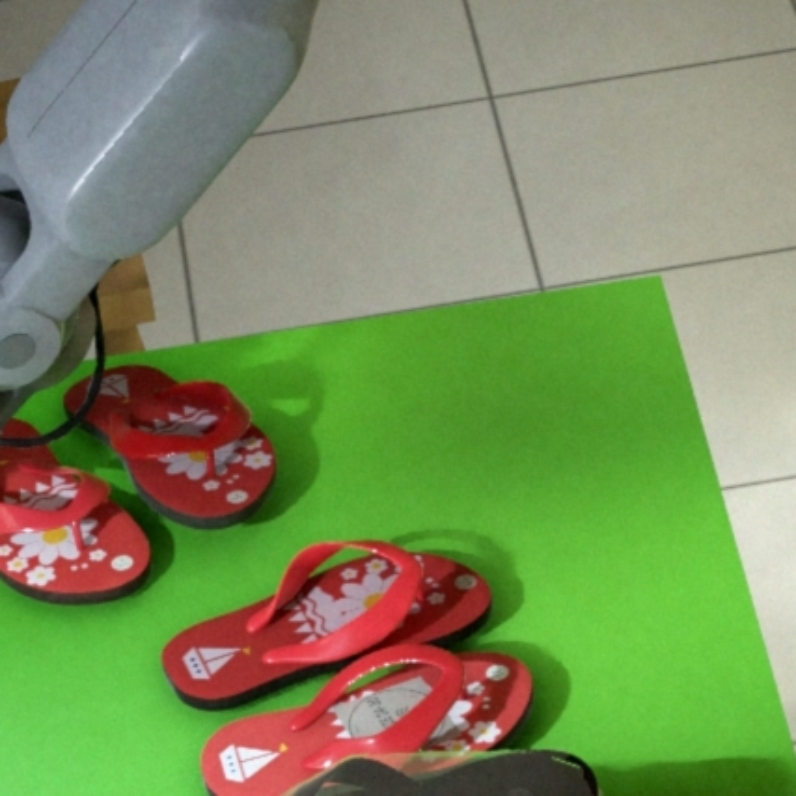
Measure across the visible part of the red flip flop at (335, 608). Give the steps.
Real span ≈ 16.8 cm
Edges: (160, 658), (471, 570)
Span in the image = sqrt((471 - 160)^2 + (658 - 570)^2) = 323 px
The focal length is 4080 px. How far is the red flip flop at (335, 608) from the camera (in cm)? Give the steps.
Depth = focal length * real span / span in the image = 4080 * 16.8 / 323 = 212.2 cm
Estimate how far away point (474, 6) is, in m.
3.919
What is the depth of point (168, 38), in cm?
196.2
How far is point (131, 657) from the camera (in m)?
2.107
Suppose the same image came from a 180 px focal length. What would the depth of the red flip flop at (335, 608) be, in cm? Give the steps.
Depth = focal length * real span / span in the image = 180 * 16.8 / 323 = 9.4 cm
